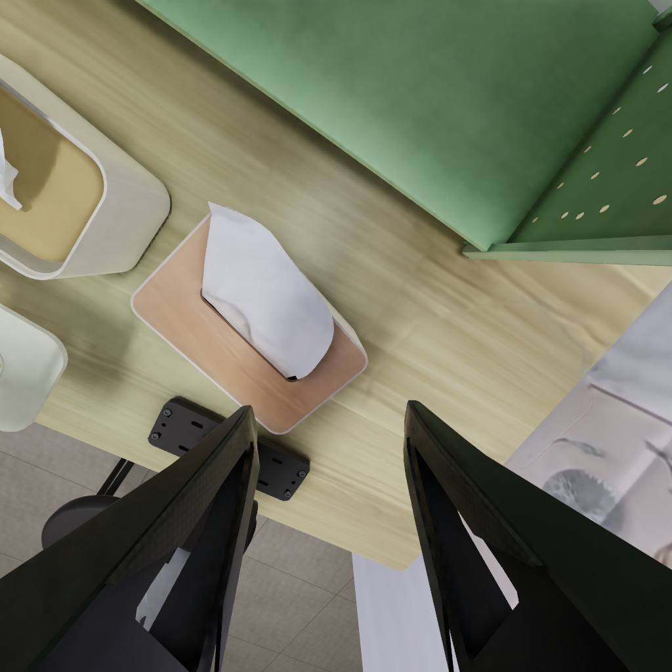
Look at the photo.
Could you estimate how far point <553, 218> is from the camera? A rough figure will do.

approximately 8 in

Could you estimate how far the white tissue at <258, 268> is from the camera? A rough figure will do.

approximately 8 in

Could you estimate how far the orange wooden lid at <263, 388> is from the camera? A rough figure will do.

approximately 10 in

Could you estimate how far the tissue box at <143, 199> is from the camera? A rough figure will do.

approximately 9 in

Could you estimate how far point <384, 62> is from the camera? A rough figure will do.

approximately 8 in

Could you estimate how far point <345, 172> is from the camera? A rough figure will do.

approximately 11 in

